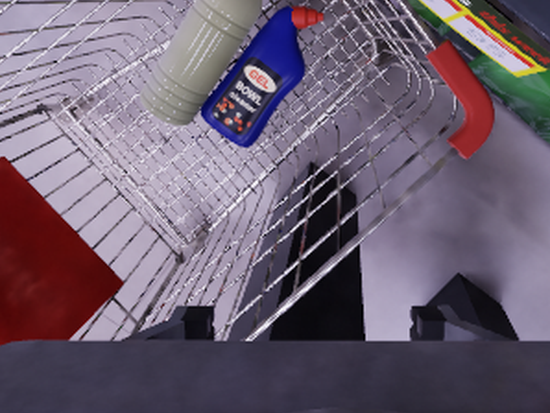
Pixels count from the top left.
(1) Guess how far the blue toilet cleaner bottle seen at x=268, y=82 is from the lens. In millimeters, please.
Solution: 657 mm
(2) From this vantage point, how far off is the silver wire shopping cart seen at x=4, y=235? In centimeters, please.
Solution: 61.6 cm
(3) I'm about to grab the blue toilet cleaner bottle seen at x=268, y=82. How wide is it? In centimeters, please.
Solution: 8.2 cm
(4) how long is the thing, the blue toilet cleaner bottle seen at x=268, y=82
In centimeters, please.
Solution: 17.2 cm
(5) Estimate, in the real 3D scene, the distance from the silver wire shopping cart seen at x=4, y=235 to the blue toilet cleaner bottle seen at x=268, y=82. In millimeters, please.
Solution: 384 mm
